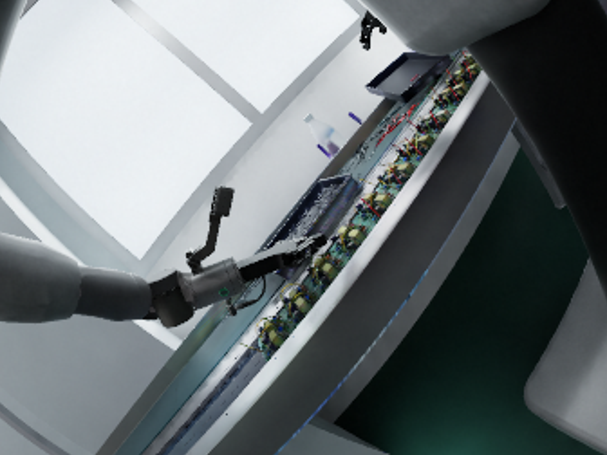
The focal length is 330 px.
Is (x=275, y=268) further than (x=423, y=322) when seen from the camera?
No

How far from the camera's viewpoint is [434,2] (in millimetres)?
163

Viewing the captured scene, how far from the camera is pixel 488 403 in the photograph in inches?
32.87

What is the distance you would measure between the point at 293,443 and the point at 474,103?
39.13 inches

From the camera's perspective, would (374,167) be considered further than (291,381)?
Yes

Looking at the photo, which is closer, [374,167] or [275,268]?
[275,268]

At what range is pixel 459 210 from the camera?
0.47m

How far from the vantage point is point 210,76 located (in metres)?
1.02

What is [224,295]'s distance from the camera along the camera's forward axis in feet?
1.54

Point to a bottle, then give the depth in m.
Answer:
(322, 134), 0.910 m

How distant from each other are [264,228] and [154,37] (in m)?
0.79

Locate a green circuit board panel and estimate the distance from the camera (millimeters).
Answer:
(309, 295), 505 millimeters

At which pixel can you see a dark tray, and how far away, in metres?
(327,217), 0.602 metres

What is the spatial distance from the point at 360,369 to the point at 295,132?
991 mm

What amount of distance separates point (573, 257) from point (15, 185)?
1970mm

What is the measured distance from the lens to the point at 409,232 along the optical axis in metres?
0.45

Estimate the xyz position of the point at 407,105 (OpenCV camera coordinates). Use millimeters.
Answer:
(244, -285, 717)

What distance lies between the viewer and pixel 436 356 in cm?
114.7

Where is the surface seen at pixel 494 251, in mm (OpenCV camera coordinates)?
(797, 115, 1237)

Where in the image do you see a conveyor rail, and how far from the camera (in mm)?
(248,428), 415 mm

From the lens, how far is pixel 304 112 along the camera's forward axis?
1133mm
